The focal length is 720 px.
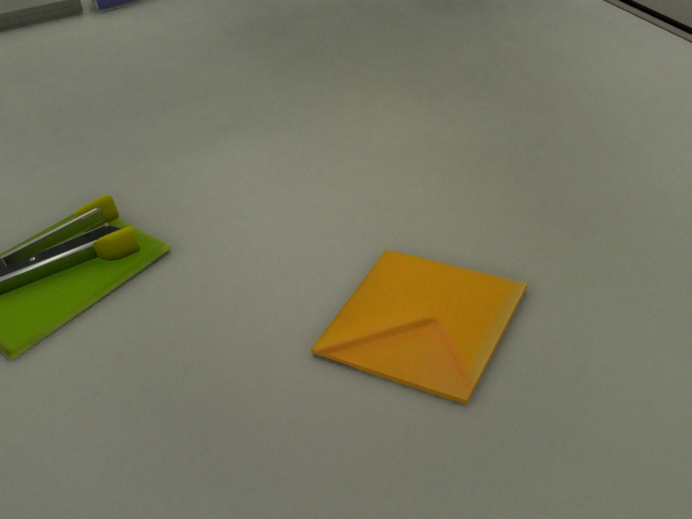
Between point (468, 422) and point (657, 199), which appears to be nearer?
point (468, 422)

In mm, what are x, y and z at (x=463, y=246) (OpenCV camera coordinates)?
(62, -7, 382)

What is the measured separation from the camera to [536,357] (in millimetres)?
322

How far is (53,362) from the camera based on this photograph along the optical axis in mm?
343

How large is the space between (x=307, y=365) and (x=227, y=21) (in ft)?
1.33

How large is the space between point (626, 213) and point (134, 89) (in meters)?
0.37

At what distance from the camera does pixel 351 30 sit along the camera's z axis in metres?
0.60

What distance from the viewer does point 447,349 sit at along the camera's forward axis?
0.33m

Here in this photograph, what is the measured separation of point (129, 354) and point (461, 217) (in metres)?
0.19

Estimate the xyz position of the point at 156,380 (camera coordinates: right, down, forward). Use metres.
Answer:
(-0.087, 0.055, 0.330)

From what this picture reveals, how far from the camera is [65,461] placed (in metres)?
0.30

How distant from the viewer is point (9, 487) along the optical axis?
0.961 feet

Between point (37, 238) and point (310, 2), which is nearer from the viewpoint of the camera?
point (37, 238)

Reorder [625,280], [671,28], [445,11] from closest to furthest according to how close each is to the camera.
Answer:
1. [625,280]
2. [671,28]
3. [445,11]

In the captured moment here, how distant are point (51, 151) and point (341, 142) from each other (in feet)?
0.65

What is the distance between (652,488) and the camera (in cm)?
27.1

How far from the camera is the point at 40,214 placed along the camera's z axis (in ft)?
1.43

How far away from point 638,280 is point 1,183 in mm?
387

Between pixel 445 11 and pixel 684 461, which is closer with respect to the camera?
pixel 684 461

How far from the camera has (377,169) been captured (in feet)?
1.45

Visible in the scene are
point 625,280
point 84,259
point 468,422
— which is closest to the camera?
point 468,422

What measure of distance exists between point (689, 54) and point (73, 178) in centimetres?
43.9

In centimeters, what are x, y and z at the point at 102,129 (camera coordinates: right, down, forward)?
(-17.2, -9.2, 50.6)
